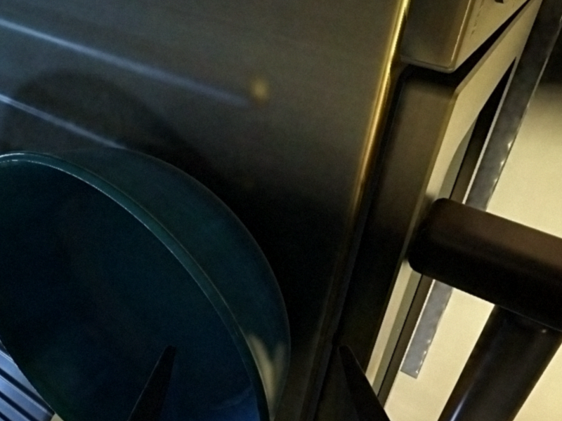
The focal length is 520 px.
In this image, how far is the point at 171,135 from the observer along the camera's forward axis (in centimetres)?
15.2

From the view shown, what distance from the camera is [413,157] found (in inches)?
4.77

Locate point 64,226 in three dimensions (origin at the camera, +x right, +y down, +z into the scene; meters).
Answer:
(-0.077, 0.006, 0.183)

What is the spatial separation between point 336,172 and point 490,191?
0.919 ft

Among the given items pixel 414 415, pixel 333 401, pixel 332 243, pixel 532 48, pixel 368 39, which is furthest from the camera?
pixel 414 415

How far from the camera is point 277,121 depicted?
0.13 meters

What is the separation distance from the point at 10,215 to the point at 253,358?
0.10 metres

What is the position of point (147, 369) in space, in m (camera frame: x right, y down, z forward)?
(-0.051, 0.061, 0.196)

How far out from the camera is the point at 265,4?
11.9 centimetres

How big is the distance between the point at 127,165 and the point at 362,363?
0.09m

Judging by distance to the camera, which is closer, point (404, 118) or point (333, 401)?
point (404, 118)

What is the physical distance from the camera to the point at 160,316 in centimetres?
18.8

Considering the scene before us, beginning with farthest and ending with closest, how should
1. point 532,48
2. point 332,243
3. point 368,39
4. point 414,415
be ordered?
point 414,415, point 532,48, point 332,243, point 368,39

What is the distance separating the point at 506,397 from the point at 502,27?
110 mm

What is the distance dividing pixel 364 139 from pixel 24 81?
4.84 inches

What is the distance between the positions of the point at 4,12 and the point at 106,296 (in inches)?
4.13

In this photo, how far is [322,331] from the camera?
0.516 ft

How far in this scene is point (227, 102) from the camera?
0.14 m

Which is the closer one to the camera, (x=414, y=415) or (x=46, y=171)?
(x=46, y=171)

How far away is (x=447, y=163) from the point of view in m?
0.15

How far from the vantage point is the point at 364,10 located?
4.30 inches

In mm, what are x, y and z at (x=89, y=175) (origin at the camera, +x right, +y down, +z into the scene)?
(-42, -8, 113)

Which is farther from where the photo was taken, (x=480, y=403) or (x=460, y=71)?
(x=480, y=403)
